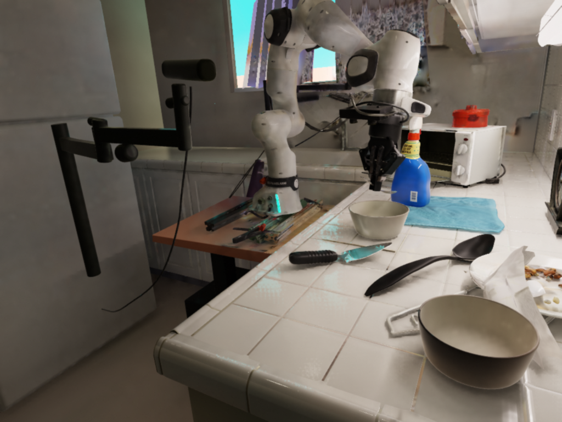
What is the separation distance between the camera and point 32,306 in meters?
1.59

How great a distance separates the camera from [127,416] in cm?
155.0

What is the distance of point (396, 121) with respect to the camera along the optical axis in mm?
808

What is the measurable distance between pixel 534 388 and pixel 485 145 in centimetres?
103.5

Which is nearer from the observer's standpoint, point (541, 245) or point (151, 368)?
point (541, 245)

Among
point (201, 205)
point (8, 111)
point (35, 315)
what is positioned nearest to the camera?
point (8, 111)

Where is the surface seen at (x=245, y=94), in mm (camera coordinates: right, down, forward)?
(-256, -841, 2601)

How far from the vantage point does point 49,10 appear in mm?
1537

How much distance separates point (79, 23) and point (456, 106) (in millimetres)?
1942

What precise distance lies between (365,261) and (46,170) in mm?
1498

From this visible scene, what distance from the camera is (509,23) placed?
1.19 meters

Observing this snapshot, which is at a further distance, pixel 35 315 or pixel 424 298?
pixel 35 315

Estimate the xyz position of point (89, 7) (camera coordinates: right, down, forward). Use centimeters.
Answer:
(-89.9, -95.0, 168.3)

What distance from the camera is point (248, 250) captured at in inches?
47.67

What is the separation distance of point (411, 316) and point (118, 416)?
152.6 centimetres

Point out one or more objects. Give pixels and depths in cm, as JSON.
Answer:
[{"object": "pie server", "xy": [304, 258], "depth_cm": 73.4}, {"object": "bowl", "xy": [463, 333], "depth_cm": 50.5}, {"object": "black serving spoon", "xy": [480, 245], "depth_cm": 76.8}, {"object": "blue towel", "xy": [447, 207], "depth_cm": 105.9}]

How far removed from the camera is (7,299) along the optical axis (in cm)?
150.7

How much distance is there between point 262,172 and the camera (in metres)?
1.83
